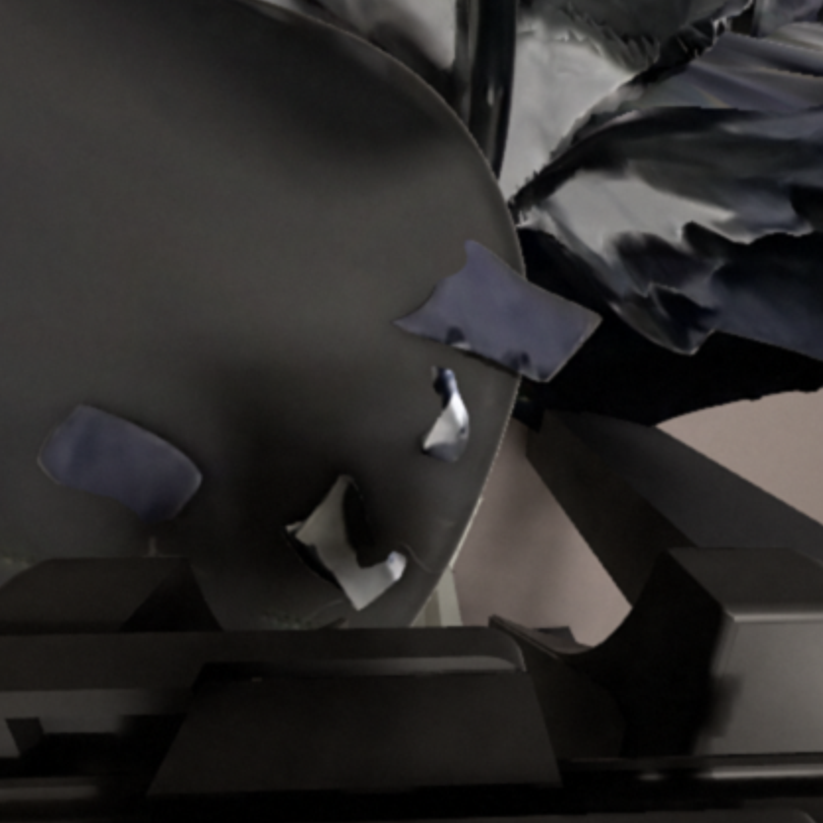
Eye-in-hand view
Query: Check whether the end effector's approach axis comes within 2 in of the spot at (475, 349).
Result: no
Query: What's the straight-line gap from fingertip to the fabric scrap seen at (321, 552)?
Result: 9.4 cm
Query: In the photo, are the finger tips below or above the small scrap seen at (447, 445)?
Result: below
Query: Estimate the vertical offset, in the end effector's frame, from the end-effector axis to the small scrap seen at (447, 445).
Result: 3.7 cm up
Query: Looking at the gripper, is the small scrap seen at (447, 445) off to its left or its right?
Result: right
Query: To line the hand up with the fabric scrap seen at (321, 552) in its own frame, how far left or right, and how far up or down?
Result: 5.5 cm left, 2.7 cm down
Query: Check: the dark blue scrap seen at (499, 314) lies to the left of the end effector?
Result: no
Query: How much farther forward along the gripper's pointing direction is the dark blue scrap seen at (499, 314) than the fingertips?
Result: 7.9 cm
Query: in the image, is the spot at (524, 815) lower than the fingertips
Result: yes
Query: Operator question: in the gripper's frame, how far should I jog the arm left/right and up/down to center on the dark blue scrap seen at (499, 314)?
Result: 4.2 cm right, 10.9 cm up
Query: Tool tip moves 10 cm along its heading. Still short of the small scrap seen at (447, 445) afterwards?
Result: no
